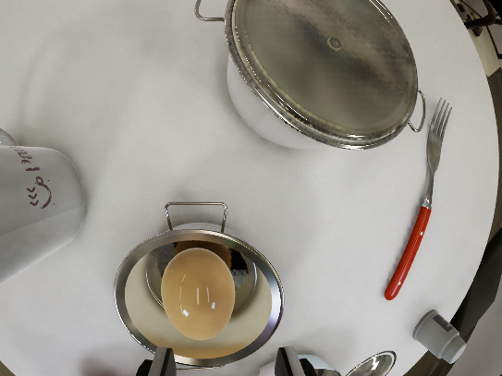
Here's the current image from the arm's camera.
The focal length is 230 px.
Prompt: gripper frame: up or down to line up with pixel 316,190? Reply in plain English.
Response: For pointing at pixel 316,190, the required vertical shift in gripper coordinates is up.

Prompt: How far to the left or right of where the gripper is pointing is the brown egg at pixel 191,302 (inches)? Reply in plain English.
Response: The lateral shift required before the jaws line up with the brown egg at pixel 191,302 is 0.7 inches to the left.

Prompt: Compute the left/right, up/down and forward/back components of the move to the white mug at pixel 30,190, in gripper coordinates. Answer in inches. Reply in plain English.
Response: In the gripper's own frame, the offset from the fingertips to the white mug at pixel 30,190 is 4.0 inches to the left, 3.0 inches up and 0.5 inches forward.

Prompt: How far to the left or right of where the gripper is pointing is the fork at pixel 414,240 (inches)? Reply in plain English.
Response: The lateral shift required before the jaws line up with the fork at pixel 414,240 is 6.6 inches to the right.

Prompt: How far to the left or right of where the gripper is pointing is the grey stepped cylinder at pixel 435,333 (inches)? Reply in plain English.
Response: The lateral shift required before the jaws line up with the grey stepped cylinder at pixel 435,333 is 9.5 inches to the right.

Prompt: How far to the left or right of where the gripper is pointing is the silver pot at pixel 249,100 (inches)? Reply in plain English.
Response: The lateral shift required before the jaws line up with the silver pot at pixel 249,100 is 0.4 inches to the right.

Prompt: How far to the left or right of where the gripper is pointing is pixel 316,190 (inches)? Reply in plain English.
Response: The lateral shift required before the jaws line up with pixel 316,190 is 2.5 inches to the right.

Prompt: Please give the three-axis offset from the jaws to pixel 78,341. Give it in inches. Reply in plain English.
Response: To bring the fingertips to pixel 78,341, the gripper must move 5.7 inches to the left, 3.2 inches down and 2.6 inches forward.

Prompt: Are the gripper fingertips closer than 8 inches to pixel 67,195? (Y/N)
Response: Y

